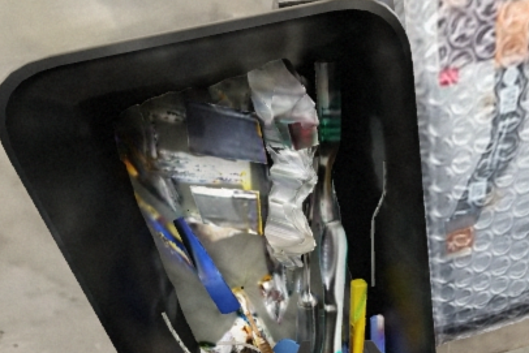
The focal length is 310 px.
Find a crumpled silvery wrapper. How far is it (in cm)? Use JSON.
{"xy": [293, 119], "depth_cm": 11.0}
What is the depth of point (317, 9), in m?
0.077
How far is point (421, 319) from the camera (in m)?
0.124
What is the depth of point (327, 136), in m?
0.121
